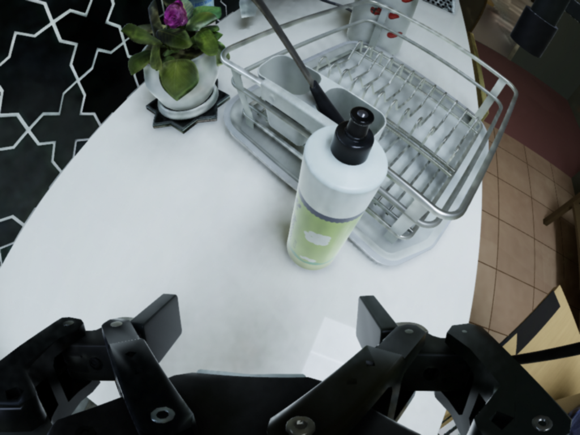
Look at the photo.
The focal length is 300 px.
**I'm trying to tell which is farther from the camera, the serving spoon near column 325, row 106 or the star tile near column 207, row 116. Use a full sentence.**
Given the serving spoon near column 325, row 106 and the star tile near column 207, row 116, the farther one from the lens is the star tile.

**Need depth of the potted plant near column 187, row 61 from the camera. Answer in millimetres. Use a full sentence.**
The potted plant near column 187, row 61 has a depth from the camera of 314 mm.

**What's the length of the vector from the potted plant near column 187, row 61 to the bottle near column 329, row 224, in millimetres? Use a full sentence.**
In the real scene, the potted plant near column 187, row 61 and the bottle near column 329, row 224 are separated by 264 mm, point to point.

**What is the depth value of pixel column 102, row 80, in millimetres? Use a full sentence.**
The depth of pixel column 102, row 80 is 378 mm.

**Find the distance between the dish rack near column 406, row 220 and the camera. Answer in millimetres. Use a full sentence.**
The dish rack near column 406, row 220 is at a depth of 294 mm.

